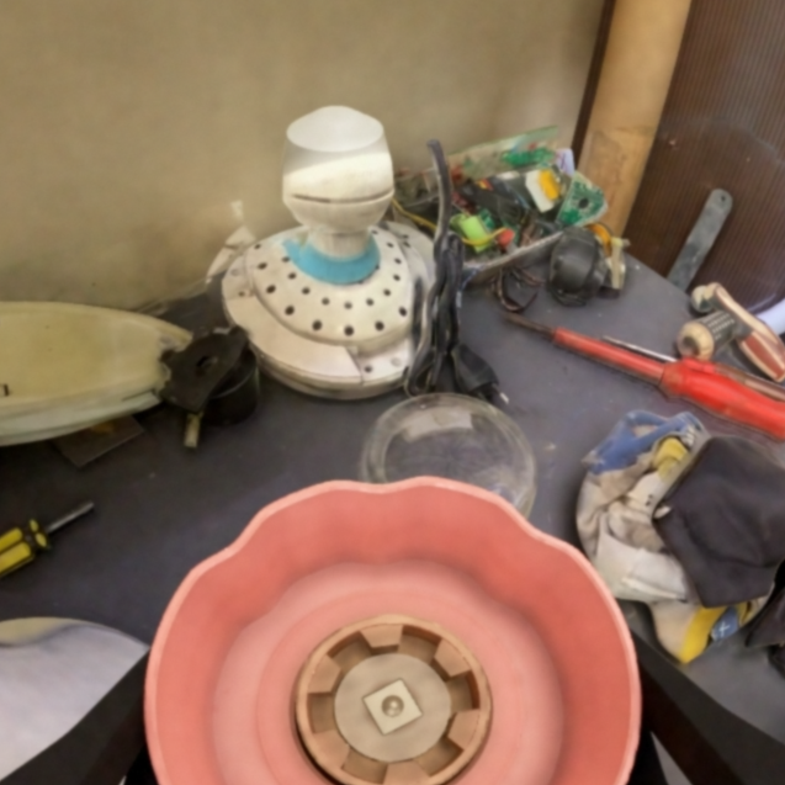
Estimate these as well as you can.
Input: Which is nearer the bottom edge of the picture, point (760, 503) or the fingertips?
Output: the fingertips
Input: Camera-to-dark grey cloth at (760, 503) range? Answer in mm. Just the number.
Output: 234
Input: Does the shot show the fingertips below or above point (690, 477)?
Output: below
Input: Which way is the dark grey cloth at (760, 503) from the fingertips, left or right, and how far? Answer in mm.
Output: 190 to the right
